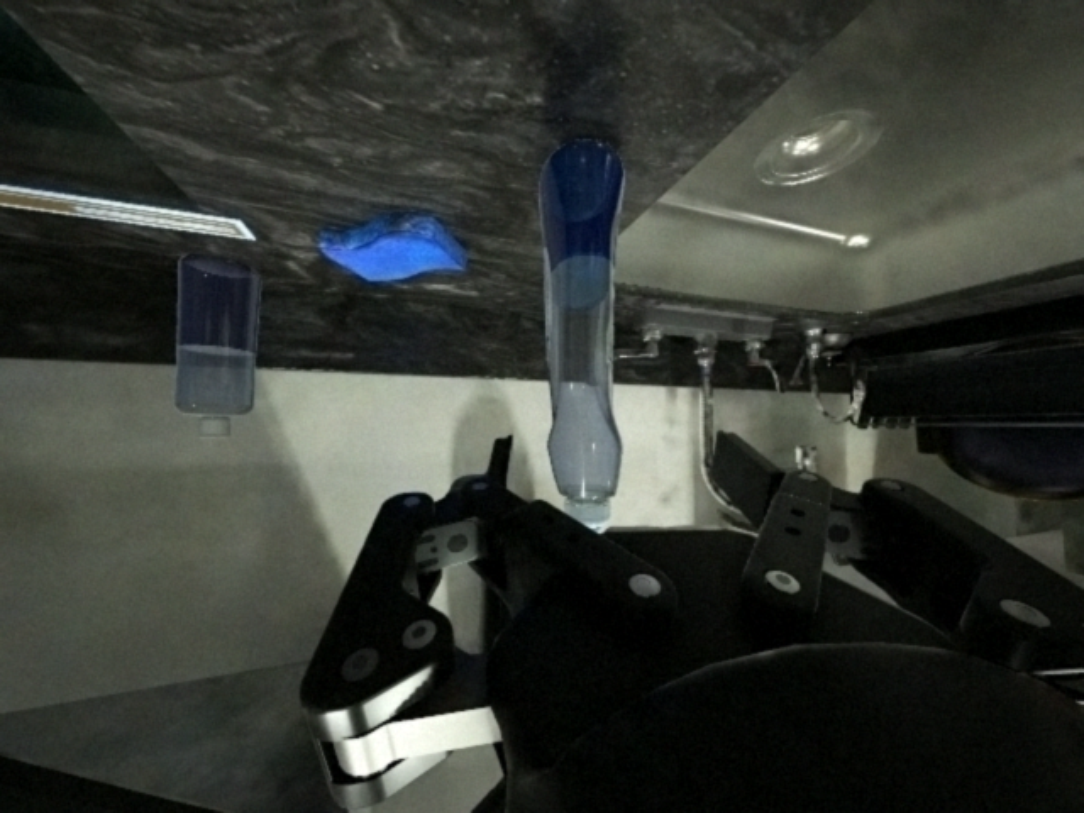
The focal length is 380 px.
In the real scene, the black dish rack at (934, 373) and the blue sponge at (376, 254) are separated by 84.2 cm, point to point.
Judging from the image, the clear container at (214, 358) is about 16.1 cm long.
